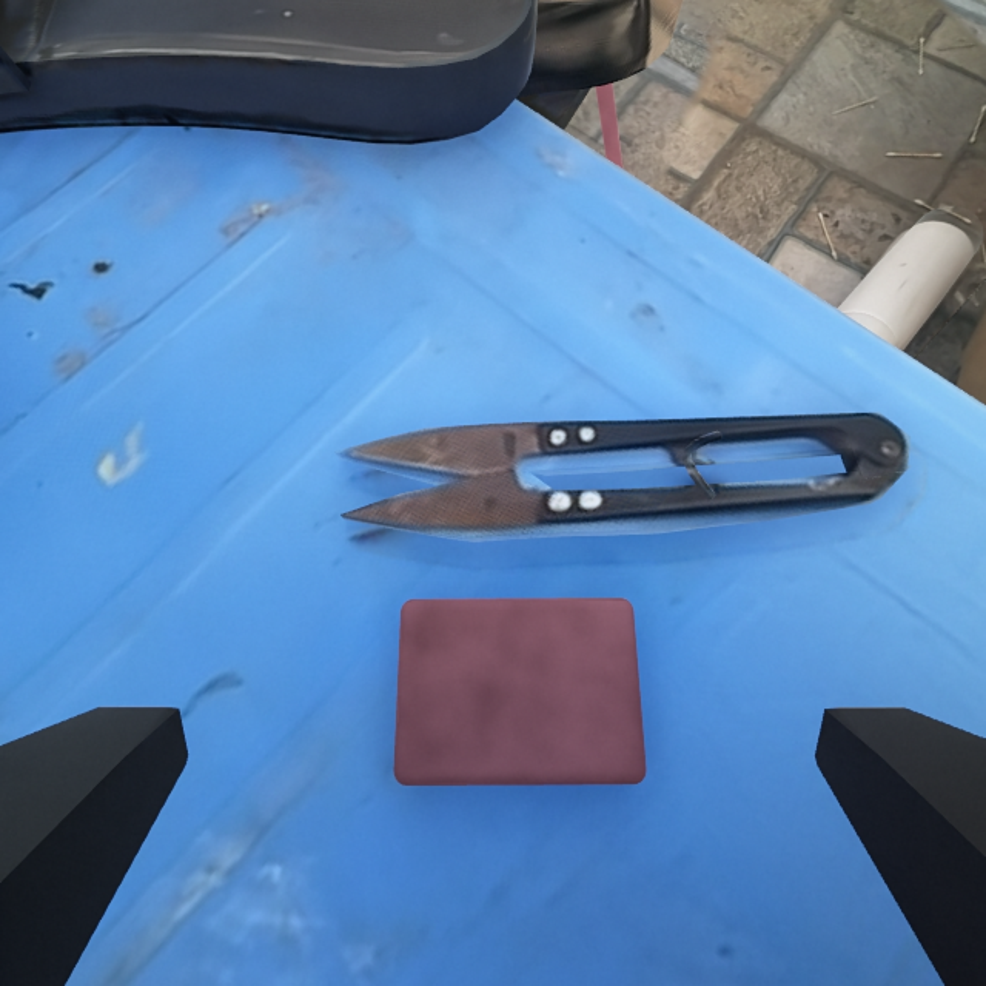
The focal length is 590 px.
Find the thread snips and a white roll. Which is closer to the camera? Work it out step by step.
Thread snips: at (499, 492), depth ≈ 14.4 cm
White roll: at (923, 256), depth ≈ 69.8 cm
Compare the depths: 14.4 < 69.8
Closer: thread snips
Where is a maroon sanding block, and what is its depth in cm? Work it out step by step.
Position in the image: (481, 670)
Opposite edges: (397, 691), (640, 691)
Size in pixels = 640 - 397 = 243 px
Real size ≈ 5.1 cm
Depth = focal length · real size / size in pixels = 590 · 5.1 / 243 = 12.4 cm
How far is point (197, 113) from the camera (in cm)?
17.9
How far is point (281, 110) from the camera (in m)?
0.175
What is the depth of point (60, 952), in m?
0.049
